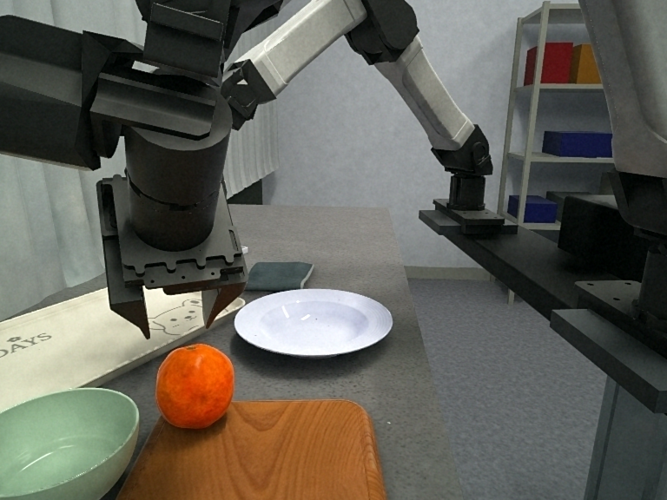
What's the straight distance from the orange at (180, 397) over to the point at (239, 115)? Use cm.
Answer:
33.1 centimetres
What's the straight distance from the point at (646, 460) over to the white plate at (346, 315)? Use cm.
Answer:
50.0 centimetres
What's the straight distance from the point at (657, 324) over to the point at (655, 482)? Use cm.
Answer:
46.8 centimetres
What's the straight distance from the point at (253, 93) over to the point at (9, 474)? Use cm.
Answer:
45.9 centimetres
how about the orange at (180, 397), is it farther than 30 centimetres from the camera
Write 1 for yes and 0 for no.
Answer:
1
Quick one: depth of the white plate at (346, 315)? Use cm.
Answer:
72.5 centimetres
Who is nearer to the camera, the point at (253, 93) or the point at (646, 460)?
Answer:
The point at (253, 93)
